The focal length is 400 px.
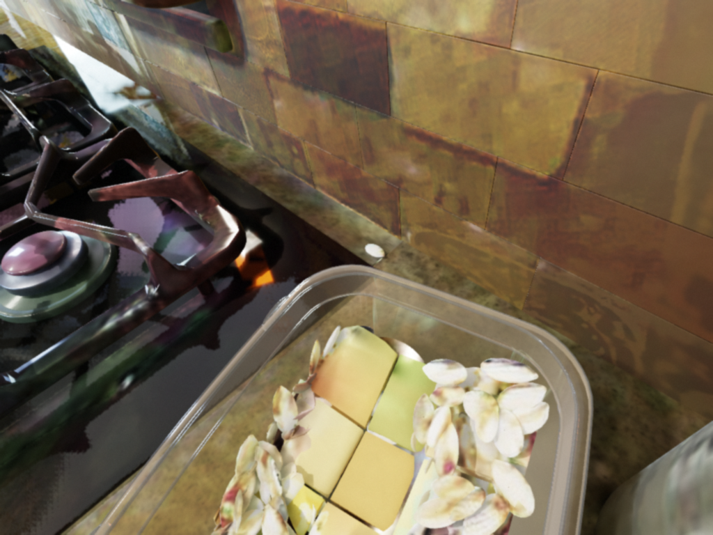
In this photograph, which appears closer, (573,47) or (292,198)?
(573,47)

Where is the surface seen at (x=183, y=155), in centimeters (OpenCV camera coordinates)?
(-17.3, -11.2, 40.2)

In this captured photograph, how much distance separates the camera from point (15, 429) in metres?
0.223

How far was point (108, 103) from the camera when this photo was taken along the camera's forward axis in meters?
0.505

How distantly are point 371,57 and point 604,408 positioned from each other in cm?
22.0

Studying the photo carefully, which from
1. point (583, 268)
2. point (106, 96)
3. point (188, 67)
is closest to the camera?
point (583, 268)

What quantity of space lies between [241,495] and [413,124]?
0.198 m

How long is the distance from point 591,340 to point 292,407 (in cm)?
16.5

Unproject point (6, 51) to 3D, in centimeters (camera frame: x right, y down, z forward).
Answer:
(-44.4, -27.3, 50.9)

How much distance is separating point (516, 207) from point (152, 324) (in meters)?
0.232

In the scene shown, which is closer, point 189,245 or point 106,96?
point 189,245

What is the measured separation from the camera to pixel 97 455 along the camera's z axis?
8.21 inches

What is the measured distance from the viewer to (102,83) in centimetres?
56.8

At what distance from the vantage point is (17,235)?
34.1 centimetres

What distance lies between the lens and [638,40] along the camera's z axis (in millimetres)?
132

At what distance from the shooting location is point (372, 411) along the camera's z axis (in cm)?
19.0

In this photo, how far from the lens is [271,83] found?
1.005 feet
